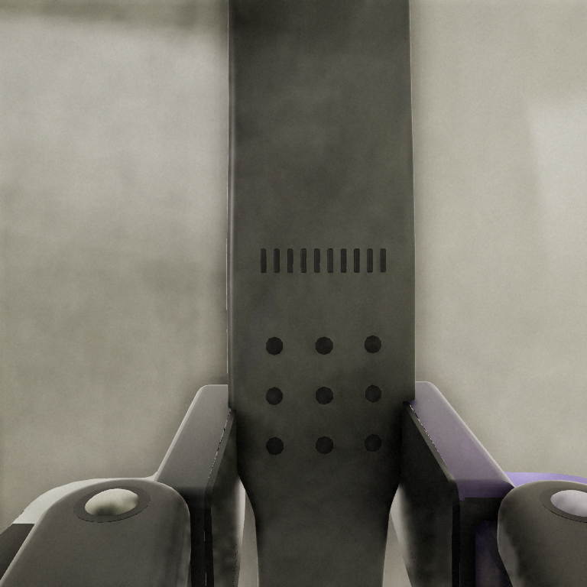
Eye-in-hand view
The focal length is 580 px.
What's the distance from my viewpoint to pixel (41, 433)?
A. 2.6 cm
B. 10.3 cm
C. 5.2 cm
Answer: B
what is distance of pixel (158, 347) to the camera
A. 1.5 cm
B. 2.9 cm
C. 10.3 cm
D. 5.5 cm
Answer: C
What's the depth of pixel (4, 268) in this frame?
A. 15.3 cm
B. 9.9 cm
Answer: B
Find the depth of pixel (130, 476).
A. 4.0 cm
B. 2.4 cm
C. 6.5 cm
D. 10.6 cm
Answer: D
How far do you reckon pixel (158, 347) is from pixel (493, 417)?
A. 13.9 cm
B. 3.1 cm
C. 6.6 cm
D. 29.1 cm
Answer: C
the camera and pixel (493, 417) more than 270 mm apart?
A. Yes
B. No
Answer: B
